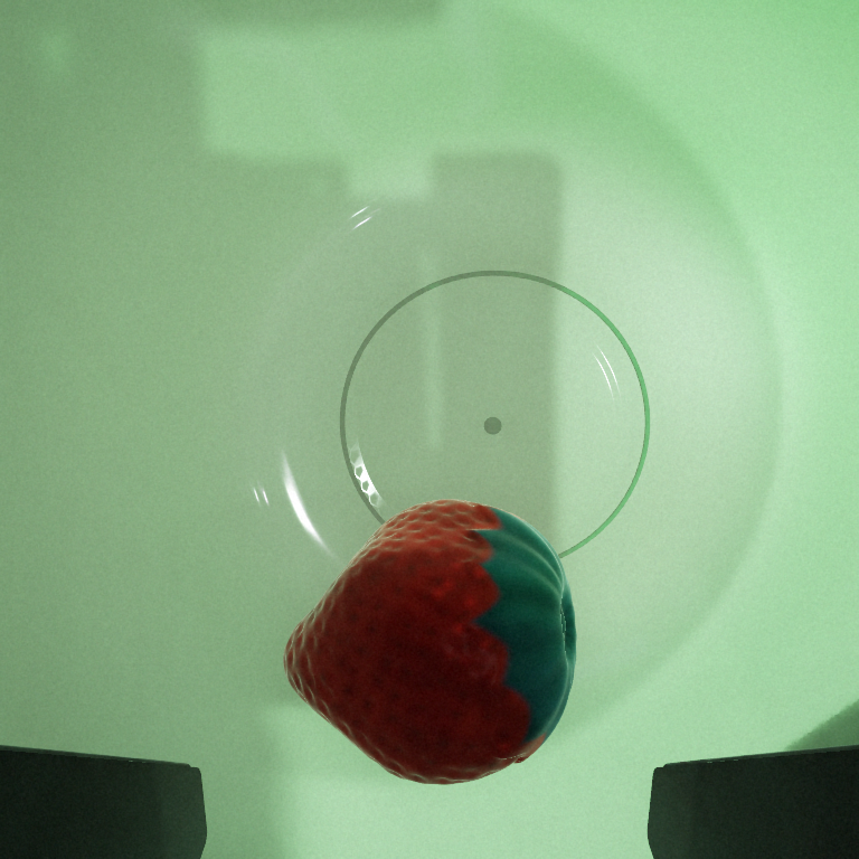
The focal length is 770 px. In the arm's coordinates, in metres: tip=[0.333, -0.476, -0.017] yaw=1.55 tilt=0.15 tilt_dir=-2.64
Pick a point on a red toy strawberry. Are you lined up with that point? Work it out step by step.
Red toy strawberry: pixel (471, 602)
Spot straight below the gripper: (432, 750)
Error right in the picture ≈ 0.005 m
Error up in the picture ≈ 0.022 m
Picture right, in the arm's axes = (cos(yaw), sin(yaw)) = (cos(1.55), sin(1.55)) = (0.021, 1.000)
Picture up, in the arm's axes = (-sin(yaw), cos(yaw)) = (-1.000, 0.021)
Move = error right × picture right + error up × picture up = 0.005 × (0.021, 1.000) + 0.022 × (-1.000, 0.021) = (-0.022, 0.005) m
Goal = tip + move = (0.333, -0.476) + (-0.022, 0.005) = (0.311, -0.471) m
Distance to move = √((-0.022)² + 0.005²) = 0.023 m
Lined up (within 0.02 m)? 0.023 ≥ 0.02, so no
